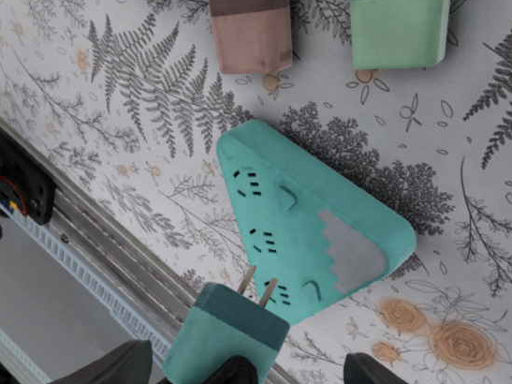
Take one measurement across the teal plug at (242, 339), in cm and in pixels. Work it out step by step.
Actual size ≈ 4.4 cm
Opposite edges: (189, 311), (276, 357)
Size in pixels = √((276 − 189)² + (357 − 311)²) = 98 px
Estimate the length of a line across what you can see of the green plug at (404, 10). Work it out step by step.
Actual size ≈ 4.4 cm
Opposite edges: (351, 10), (449, 10)
Size in pixels = 449 − 351 = 98 px
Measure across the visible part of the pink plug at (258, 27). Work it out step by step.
Actual size ≈ 4.4 cm
Opposite edges: (212, 32), (290, 24)
Size in pixels = √((290 − 212)² + (32 − 24)²) = 78 px
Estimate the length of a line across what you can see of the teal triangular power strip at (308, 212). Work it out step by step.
Actual size ≈ 12.4 cm
Opposite edges: (260, 120), (352, 295)
Size in pixels = √((352 − 260)² + (295 − 120)²) = 198 px
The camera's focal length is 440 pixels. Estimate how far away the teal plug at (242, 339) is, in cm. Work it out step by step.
Distance = focal length × actual size ÷ size in pixels = 440 × 4.4 ÷ 98 = 19.8 cm
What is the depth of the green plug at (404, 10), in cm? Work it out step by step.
Distance = focal length × actual size ÷ size in pixels = 440 × 4.4 ÷ 98 = 19.8 cm
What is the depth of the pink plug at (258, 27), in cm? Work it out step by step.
Distance = focal length × actual size ÷ size in pixels = 440 × 4.4 ÷ 78 = 24.8 cm
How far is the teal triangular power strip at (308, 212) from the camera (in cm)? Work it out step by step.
Distance = focal length × actual size ÷ size in pixels = 440 × 12.4 ÷ 198 = 27.6 cm
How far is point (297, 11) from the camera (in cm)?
25.0
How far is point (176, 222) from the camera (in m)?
0.388
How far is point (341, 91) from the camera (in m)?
0.257
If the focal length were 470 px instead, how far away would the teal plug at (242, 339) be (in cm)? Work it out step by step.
Distance = focal length × actual size ÷ size in pixels = 470 × 4.4 ÷ 98 = 21.1 cm
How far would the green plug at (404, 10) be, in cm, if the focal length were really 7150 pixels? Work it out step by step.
Distance = focal length × actual size ÷ size in pixels = 7150 × 4.4 ÷ 98 = 321.0 cm
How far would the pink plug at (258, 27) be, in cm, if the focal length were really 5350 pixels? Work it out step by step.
Distance = focal length × actual size ÷ size in pixels = 5350 × 4.4 ÷ 78 = 301.8 cm
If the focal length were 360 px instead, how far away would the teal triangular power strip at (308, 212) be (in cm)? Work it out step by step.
Distance = focal length × actual size ÷ size in pixels = 360 × 12.4 ÷ 198 = 22.5 cm
